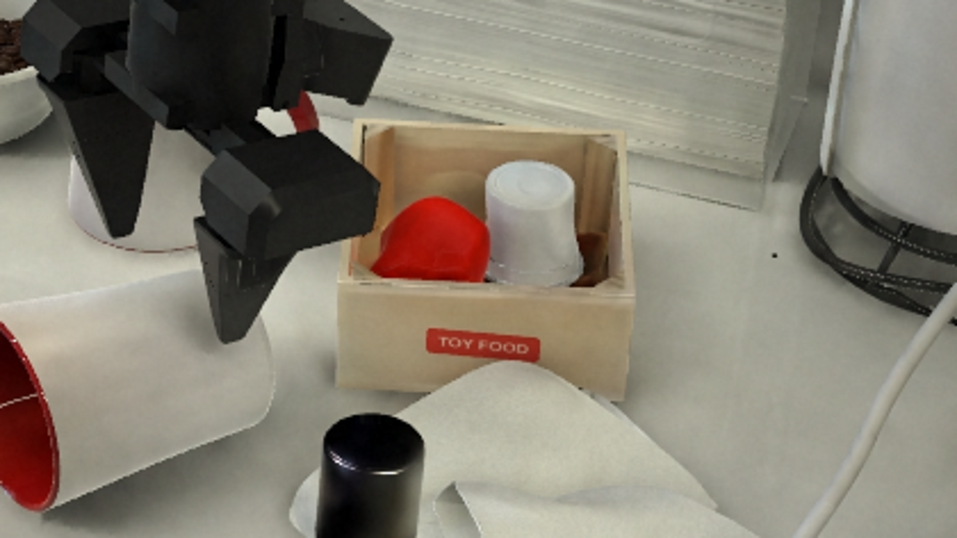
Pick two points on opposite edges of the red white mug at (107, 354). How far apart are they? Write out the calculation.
True size ≈ 7.9 cm
Edges: (82, 292), (152, 464)
Size in pixels = √((152 - 82)² + (464 - 292)²) = 186 px
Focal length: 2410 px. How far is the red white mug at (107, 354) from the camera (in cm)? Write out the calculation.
Depth = focal length · true size / size in pixels = 2410 · 7.9 / 186 = 102.4 cm
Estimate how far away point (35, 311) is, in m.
1.000
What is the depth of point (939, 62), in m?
1.089
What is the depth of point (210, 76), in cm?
94.1
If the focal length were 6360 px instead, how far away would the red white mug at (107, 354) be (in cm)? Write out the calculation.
Depth = focal length · true size / size in pixels = 6360 · 7.9 / 186 = 270.1 cm
